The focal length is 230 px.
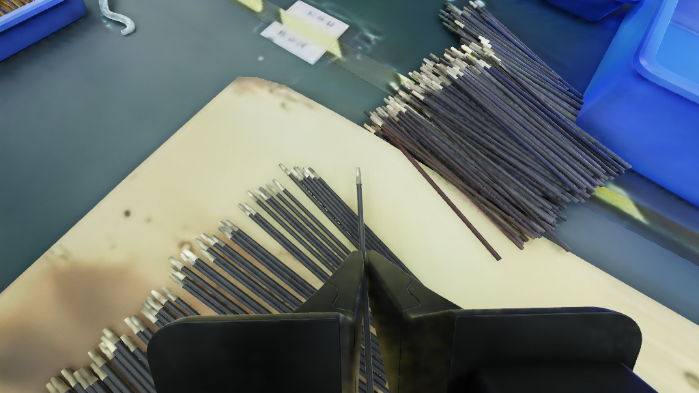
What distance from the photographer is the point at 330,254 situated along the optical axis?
0.449ft

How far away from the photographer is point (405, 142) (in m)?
0.160

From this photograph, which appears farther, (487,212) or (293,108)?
(293,108)

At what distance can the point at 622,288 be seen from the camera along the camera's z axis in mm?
141

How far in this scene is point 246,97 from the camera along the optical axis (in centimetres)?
17.4

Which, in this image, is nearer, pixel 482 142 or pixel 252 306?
pixel 252 306

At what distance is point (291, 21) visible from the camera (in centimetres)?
22.3

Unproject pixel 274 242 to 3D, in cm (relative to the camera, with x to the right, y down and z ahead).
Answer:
(-4.6, 2.8, 14.0)

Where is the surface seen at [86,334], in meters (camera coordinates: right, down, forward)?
(-0.139, 0.073, 0.121)

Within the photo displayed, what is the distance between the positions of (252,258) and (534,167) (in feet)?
0.653

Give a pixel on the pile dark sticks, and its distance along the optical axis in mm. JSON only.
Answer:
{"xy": [547, 118], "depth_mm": 175}

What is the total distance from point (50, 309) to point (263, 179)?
0.130 meters

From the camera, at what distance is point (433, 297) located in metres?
0.061

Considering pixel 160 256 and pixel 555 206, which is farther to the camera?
pixel 555 206

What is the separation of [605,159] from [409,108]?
14.9 centimetres

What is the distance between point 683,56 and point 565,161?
9.08 inches

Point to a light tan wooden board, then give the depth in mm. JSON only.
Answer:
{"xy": [239, 150], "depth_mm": 159}

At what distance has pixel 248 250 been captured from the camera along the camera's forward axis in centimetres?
13.6

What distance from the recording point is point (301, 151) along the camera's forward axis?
16.1cm
